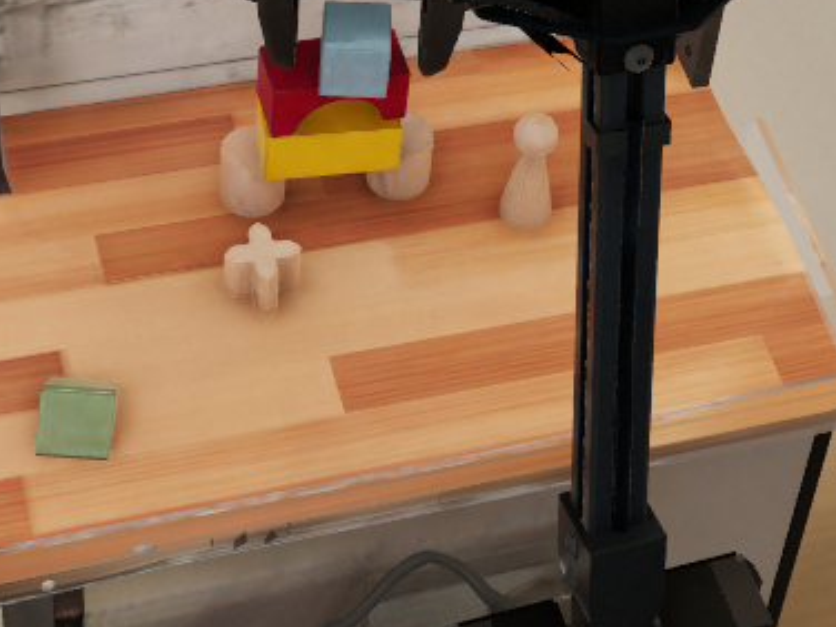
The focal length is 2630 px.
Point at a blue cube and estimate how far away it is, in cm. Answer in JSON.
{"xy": [354, 43], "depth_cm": 111.4}
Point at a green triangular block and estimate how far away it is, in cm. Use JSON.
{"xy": [90, 430], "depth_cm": 108.0}
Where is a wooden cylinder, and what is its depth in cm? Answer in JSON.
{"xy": [234, 158], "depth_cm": 117.3}
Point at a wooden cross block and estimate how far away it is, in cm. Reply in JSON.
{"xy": [259, 272], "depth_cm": 113.3}
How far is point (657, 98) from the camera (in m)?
0.772
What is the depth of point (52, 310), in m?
1.133
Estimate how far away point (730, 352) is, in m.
1.173
